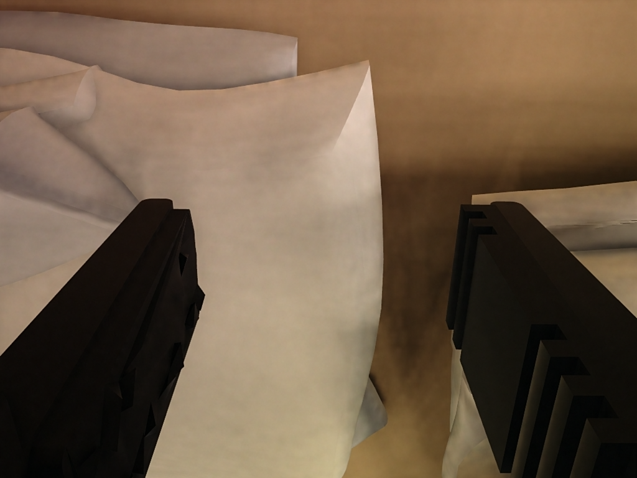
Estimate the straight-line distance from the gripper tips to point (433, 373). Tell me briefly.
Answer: That's about 12 centimeters.
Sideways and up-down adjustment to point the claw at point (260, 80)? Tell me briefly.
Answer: Approximately 1 centimeter to the left and 2 centimeters up.
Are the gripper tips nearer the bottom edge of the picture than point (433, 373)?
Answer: No.
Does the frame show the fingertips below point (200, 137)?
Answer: Yes.
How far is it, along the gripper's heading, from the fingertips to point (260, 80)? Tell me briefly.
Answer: Estimated 2 centimeters.
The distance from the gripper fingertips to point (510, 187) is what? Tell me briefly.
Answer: My estimate: 8 centimeters.
